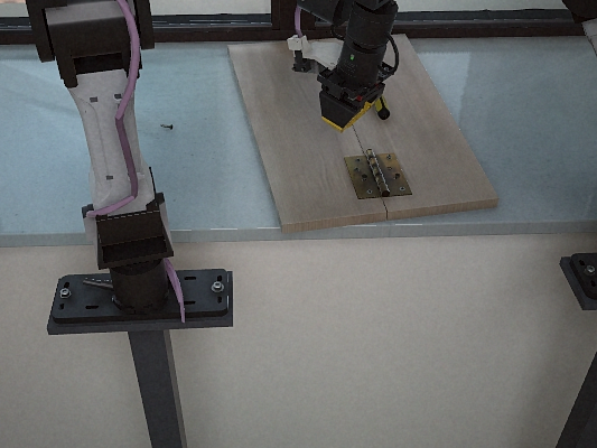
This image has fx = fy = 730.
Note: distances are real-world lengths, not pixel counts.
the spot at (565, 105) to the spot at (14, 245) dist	89 cm
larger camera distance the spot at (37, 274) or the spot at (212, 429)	the spot at (212, 429)
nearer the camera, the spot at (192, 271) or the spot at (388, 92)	the spot at (192, 271)
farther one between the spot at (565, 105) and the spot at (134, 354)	the spot at (565, 105)
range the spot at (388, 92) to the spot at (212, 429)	67 cm
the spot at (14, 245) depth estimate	97 cm
